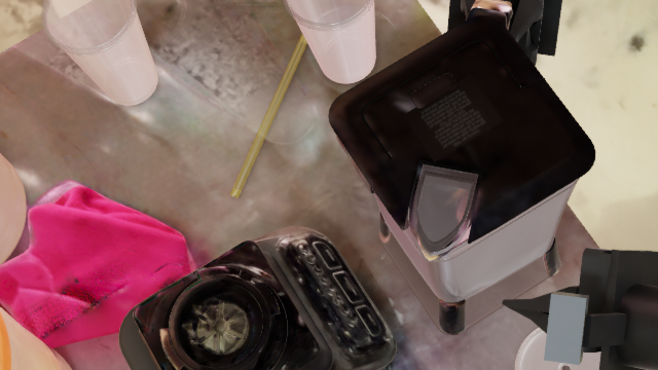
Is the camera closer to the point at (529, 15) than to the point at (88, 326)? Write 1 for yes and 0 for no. 1
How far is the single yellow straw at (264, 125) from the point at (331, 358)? 32.8 cm
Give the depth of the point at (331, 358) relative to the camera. 115.5 cm
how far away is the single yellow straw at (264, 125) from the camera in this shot 138.9 cm
